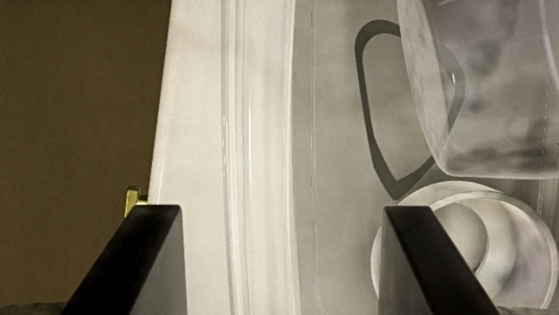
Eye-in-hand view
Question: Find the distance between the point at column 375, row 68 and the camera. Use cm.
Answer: The depth of the point at column 375, row 68 is 16.9cm.

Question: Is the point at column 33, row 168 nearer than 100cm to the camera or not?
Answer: Yes

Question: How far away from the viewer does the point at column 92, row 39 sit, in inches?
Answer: The estimated depth of the point at column 92, row 39 from the camera is 24.7in.

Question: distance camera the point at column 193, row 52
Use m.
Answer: From the viewpoint of this photo, the point at column 193, row 52 is 0.162m away.

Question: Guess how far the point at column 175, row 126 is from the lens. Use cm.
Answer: The camera sees the point at column 175, row 126 at a depth of 16.6cm.

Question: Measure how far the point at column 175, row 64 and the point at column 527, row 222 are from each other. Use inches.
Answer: The segment joining the point at column 175, row 64 and the point at column 527, row 222 has a length of 3.8in.

